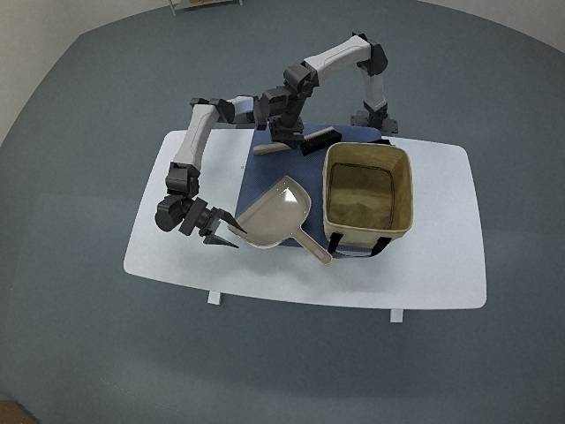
**Question:** Would you say the beige dustpan at column 280, row 222 or point column 417, row 403 is farther from the camera?
**Answer:** point column 417, row 403

**Question:** i need the depth for point column 348, row 77
**Answer:** about 208.4 centimeters

**Question:** Order point column 132, row 344 and the beige fabric basket at column 370, row 190 by distance to the camera: which is closest?
**Answer:** the beige fabric basket at column 370, row 190

**Question:** Camera-wise, point column 417, row 273 or the beige brush at column 322, row 136, which is closer?
**Answer:** point column 417, row 273

**Question:** point column 372, row 375 or point column 372, row 275 nearer to camera
**Answer:** point column 372, row 275

**Question:** From the camera, how far is point column 335, row 275?
**Answer:** about 76.6 centimeters

**Question:** Give the 3D distance separating the beige dustpan at column 280, row 222 and the beige fabric basket at column 370, row 190.
**Answer:** about 28.9 centimeters

